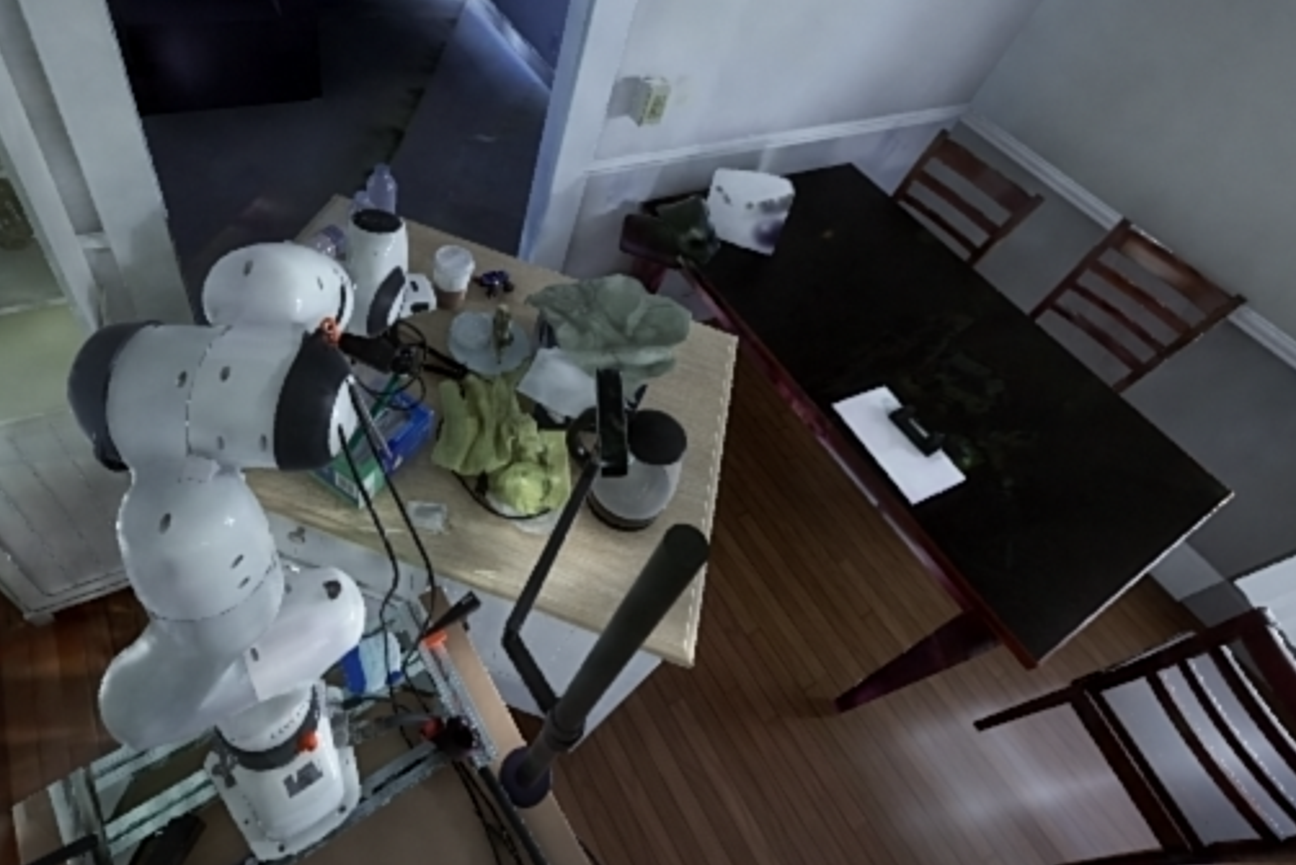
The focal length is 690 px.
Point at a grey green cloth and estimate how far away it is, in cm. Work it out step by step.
Position in the image: (628, 342)
Endpoints: (545, 286), (676, 365)
Apparent size = √((676 - 545)² + (365 - 286)²) = 153 px
Physical size ≈ 29.6 cm
Distance = focal length · physical size / apparent size = 690 · 29.6 / 153 = 133.5 cm
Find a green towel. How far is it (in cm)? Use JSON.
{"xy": [535, 473], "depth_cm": 123.7}
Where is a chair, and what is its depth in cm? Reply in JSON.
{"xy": [1201, 747], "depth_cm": 152.4}
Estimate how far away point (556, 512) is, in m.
1.249
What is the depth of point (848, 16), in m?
2.025
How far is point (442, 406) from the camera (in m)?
1.352
